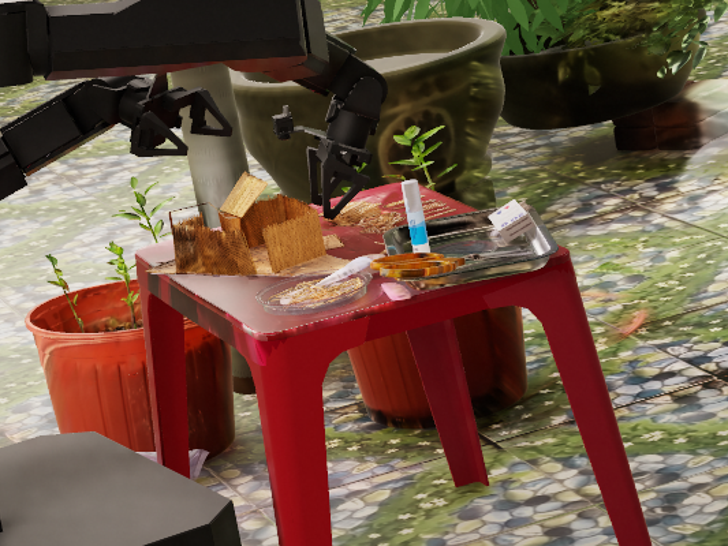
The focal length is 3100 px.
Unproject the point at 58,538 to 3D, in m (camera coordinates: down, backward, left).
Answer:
(0.347, -4.044, 0.399)

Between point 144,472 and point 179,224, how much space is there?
0.346 metres

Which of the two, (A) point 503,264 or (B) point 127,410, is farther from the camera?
(B) point 127,410

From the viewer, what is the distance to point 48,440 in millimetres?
4491

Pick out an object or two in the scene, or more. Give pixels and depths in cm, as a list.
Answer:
- glue stick [418,217]: 404.9 cm
- orange handled scissors [444,265]: 392.7 cm
- small box [515,225]: 406.0 cm

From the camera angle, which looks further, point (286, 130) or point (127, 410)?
point (127, 410)

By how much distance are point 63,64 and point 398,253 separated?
1.744ft

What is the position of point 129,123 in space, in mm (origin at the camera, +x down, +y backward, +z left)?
(-216, -4465, 339)

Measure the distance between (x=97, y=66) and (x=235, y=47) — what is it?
178 millimetres

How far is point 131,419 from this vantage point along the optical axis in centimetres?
498.8

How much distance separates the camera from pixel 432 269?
3916 millimetres

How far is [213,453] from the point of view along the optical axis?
16.634ft

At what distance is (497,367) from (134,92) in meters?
0.899

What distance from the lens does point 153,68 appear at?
3.922 m

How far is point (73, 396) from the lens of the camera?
501.1 centimetres

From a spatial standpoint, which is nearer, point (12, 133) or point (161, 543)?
point (161, 543)

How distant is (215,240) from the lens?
4.189 metres

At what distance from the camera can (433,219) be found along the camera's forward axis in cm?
419.8
